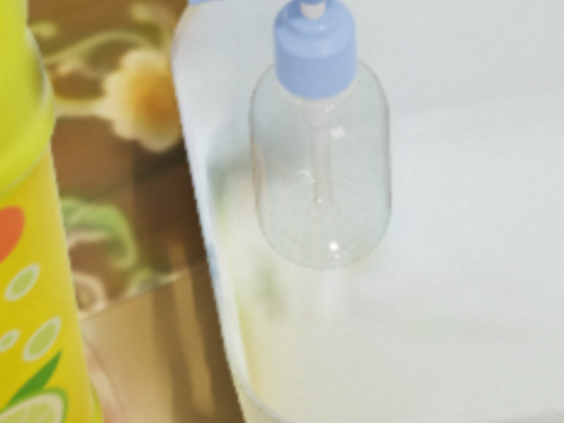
The surface at <52, 339> — depth, in mm?

690 millimeters

Measure the clear pump bottle at pixel <346, 193> to the surface at <52, 339>, straight line. Report lengths in mm.

115 millimeters

Depth reading at the clear pump bottle at pixel <346, 193>, in mm?

778 millimeters

What's the camera depth reading for the surface at <499, 132>, in mm?

830 millimeters

Work out how far the surface at <20, 202> is from the camera's viewpoint. Report lengths in mm.

646 millimeters

Work out how far the surface at <370, 23> is from the camera's viewpoint. Report lengths in mm.

803 millimeters

